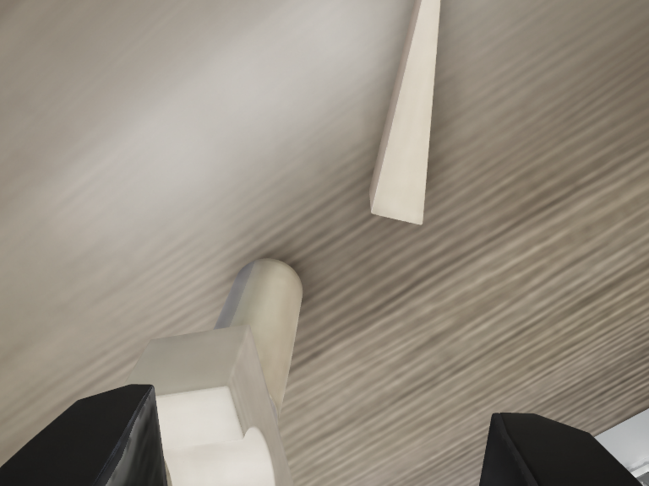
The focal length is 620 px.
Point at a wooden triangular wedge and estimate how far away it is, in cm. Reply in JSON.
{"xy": [408, 153], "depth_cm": 21.1}
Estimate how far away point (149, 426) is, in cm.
8.9
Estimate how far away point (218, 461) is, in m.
0.166
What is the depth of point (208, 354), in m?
0.156
